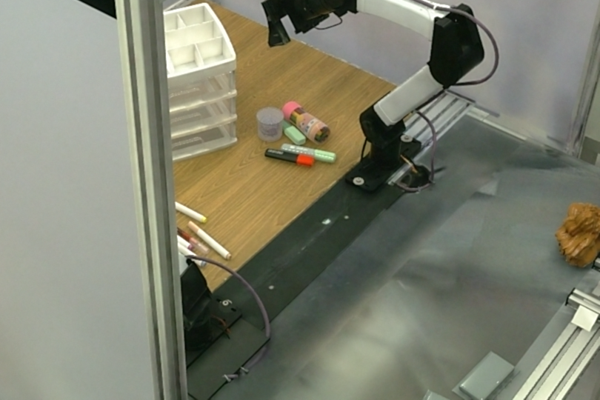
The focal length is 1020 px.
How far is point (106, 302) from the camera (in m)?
1.26
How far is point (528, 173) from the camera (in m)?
2.13
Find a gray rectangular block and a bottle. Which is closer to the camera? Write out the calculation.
Gray rectangular block: at (496, 380), depth ≈ 171.0 cm
Bottle: at (313, 129), depth ≈ 220.0 cm
Compare the depths: 171.0 < 220.0
Closer: gray rectangular block
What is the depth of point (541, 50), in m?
2.14
